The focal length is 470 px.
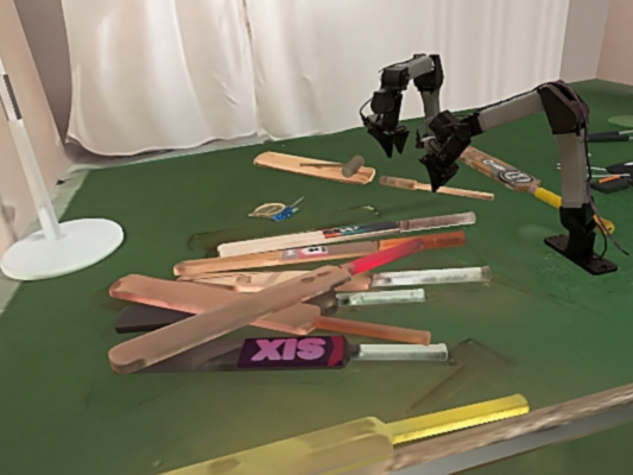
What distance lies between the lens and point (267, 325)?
107.2 cm

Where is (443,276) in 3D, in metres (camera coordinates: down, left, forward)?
(0.098, -0.321, 1.212)

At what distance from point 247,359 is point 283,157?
133.9 cm

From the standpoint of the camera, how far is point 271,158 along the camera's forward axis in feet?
7.205

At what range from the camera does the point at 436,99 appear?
1.801m

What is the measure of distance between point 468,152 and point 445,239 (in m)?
0.786

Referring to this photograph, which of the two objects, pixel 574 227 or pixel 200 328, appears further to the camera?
pixel 574 227

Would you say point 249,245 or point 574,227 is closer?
point 574,227

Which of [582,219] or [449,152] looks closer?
[582,219]

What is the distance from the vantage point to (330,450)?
779 millimetres

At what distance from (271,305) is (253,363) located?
136 millimetres

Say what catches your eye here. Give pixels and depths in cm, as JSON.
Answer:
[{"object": "black bat", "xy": [280, 353], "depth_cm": 101.0}, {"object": "brown wooden bat", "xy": [189, 303], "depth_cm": 115.3}, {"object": "cricket bat", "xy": [216, 265], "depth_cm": 133.4}]

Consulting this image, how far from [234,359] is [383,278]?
44.0 cm

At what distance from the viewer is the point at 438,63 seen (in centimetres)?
171.0

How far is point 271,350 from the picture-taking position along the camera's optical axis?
40.18 inches

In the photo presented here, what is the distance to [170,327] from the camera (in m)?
1.020

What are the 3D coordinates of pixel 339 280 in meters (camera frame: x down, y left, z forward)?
(0.106, -0.055, 1.161)

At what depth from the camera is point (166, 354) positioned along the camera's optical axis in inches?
36.64
